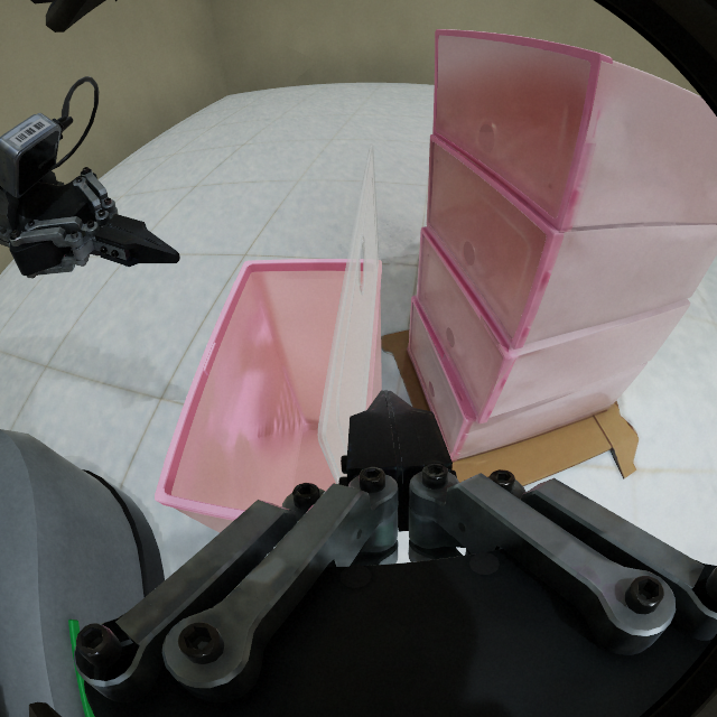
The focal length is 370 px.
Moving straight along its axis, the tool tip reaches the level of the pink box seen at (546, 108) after 7.5 centimetres.
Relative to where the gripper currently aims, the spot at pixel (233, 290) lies 10.9 centimetres to the left and 2.3 centimetres up.
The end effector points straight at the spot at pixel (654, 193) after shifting 20.1 centimetres to the right and 11.3 centimetres up.
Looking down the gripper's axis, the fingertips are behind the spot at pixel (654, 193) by 8.2 centimetres.
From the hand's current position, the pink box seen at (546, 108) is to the right.
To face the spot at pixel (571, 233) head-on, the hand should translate 12.7 centimetres to the right and 7.2 centimetres up.
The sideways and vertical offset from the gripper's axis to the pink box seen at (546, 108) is 10.2 centimetres to the right and 15.0 centimetres up.
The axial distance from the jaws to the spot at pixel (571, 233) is 8.7 centimetres.
